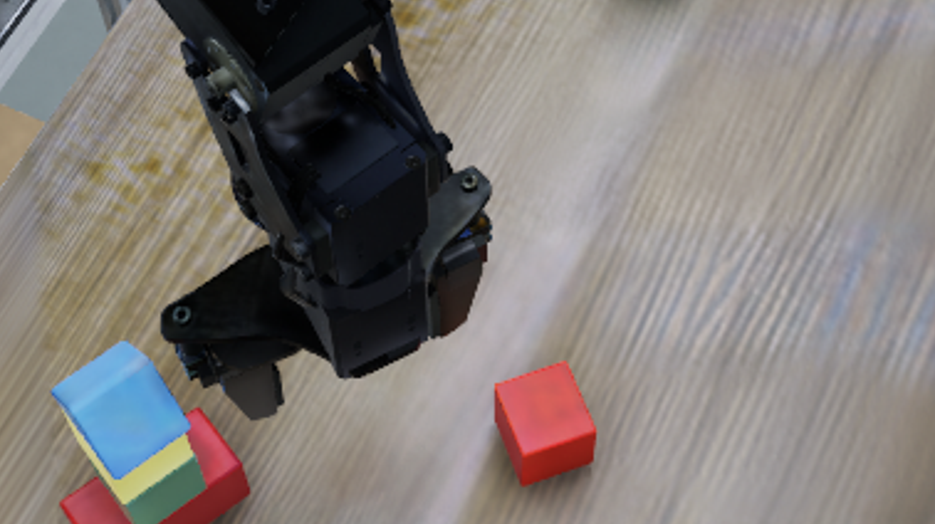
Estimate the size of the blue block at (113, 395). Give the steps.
Actual span: about 3.8 cm
Endpoints: (91, 363), (155, 453)
Span in the image = sqrt((155 - 91)^2 + (453 - 363)^2) = 110 px
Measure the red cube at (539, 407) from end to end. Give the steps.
Actual span: about 3.9 cm
Endpoints: (527, 373), (562, 471)
Span in the image = sqrt((562 - 527)^2 + (471 - 373)^2) = 104 px
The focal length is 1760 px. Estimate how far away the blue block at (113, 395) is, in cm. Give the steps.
Depth = focal length * actual span / span in the image = 1760 * 3.8 / 110 = 60.8 cm
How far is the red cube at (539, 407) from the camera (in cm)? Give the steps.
Depth = focal length * actual span / span in the image = 1760 * 3.9 / 104 = 66.0 cm
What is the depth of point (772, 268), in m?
0.695
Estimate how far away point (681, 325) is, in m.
0.684
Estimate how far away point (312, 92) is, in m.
0.439
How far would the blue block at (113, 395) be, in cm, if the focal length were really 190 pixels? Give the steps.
Depth = focal length * actual span / span in the image = 190 * 3.8 / 110 = 6.6 cm
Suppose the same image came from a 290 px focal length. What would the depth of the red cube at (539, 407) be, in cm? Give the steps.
Depth = focal length * actual span / span in the image = 290 * 3.9 / 104 = 10.9 cm
